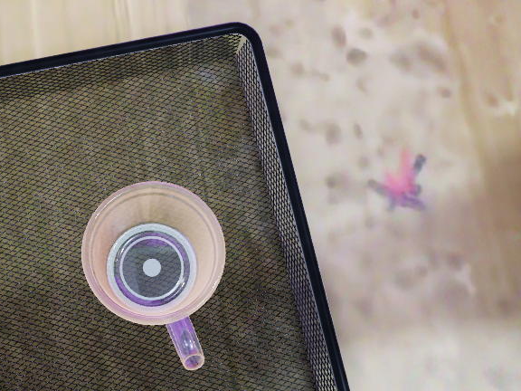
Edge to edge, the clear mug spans 7 centimetres.
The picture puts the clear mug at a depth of 49 centimetres.
